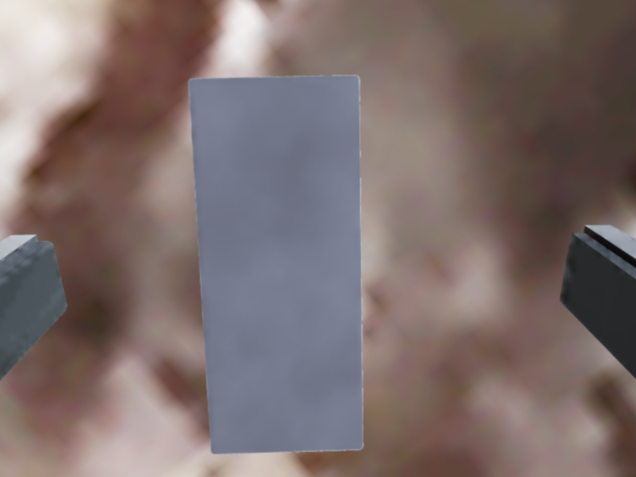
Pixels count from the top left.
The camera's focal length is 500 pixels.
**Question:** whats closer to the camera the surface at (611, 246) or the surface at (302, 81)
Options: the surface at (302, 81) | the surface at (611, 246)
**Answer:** the surface at (611, 246)

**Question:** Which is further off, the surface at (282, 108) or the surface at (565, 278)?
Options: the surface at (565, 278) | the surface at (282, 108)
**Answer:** the surface at (282, 108)

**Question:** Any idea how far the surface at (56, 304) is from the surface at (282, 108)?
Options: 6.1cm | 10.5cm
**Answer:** 6.1cm

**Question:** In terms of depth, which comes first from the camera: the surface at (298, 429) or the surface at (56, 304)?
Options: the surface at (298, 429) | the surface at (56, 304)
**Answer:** the surface at (56, 304)

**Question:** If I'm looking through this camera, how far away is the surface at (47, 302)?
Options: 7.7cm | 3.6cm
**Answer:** 7.7cm

